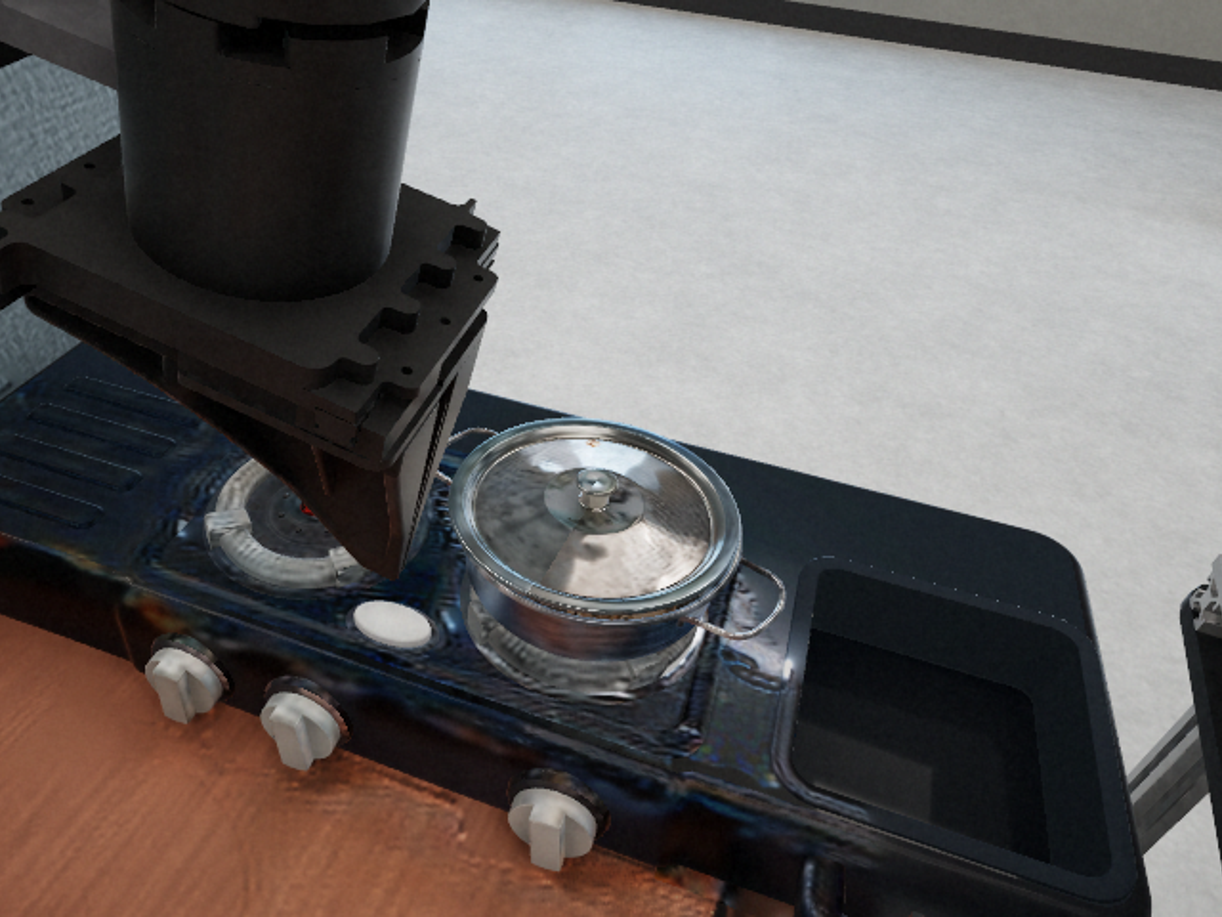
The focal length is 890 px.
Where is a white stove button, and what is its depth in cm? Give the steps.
Pixel: (409, 625)
Edges: (355, 612), (431, 637)
Size in pixels = √((431 - 355)² + (637 - 612)²) = 80 px
True size ≈ 2.9 cm
Distance = focal length · true size / size in pixels = 890 · 2.9 / 80 = 32.3 cm
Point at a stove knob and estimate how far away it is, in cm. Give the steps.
Pixel: (298, 732)
Edges: (275, 740), (328, 712)
Size in pixels = √((328 - 275)² + (740 - 712)²) = 60 px
True size ≈ 2.1 cm
Distance = focal length · true size / size in pixels = 890 · 2.1 / 60 = 31.1 cm
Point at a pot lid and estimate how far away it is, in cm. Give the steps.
Pixel: (535, 476)
Edges: (449, 516), (738, 516)
Size in pixels = 738 - 449 = 289 px
True size ≈ 9.8 cm
Distance = focal length · true size / size in pixels = 890 · 9.8 / 289 = 30.2 cm
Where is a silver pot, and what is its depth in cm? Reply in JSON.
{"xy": [556, 625], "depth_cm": 28.0}
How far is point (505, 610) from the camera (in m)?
0.29
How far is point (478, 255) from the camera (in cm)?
21.9
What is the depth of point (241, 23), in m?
0.14
